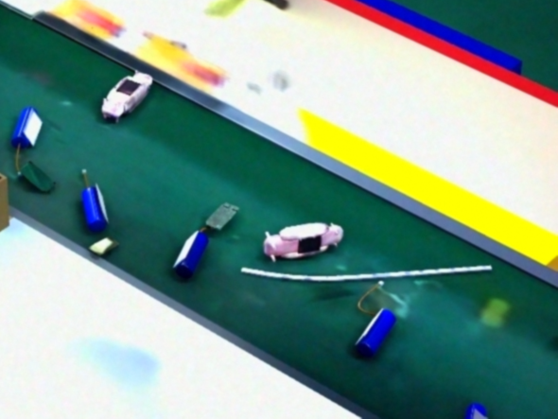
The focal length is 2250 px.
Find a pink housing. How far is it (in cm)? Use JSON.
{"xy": [296, 242], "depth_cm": 259.0}
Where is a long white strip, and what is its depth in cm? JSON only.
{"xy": [275, 276], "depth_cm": 257.2}
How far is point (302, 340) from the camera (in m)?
2.491
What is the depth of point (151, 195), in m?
2.695
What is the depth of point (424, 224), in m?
2.656
